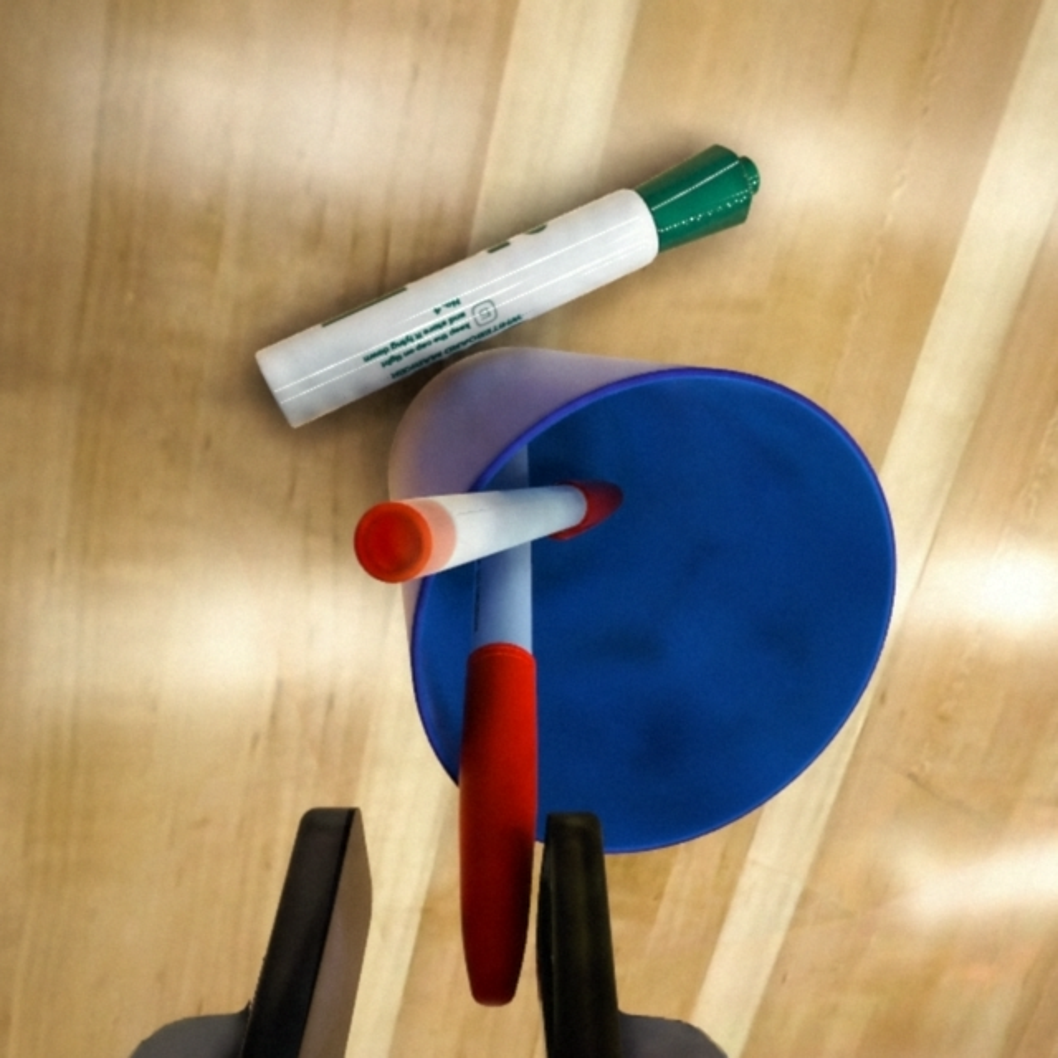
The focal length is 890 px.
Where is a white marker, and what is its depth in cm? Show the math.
Position in the image: (548, 270)
Opposite edges: (271, 392), (652, 221)
Apparent size = √((652 - 271)² + (392 - 221)²) = 418 px
True size ≈ 9.1 cm
Distance from the camera = focal length × true size / apparent size = 890 × 9.1 / 418 = 19.4 cm
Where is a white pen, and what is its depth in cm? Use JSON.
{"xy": [435, 543], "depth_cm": 8.6}
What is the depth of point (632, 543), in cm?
22.2
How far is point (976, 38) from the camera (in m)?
0.223
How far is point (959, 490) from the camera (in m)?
0.267
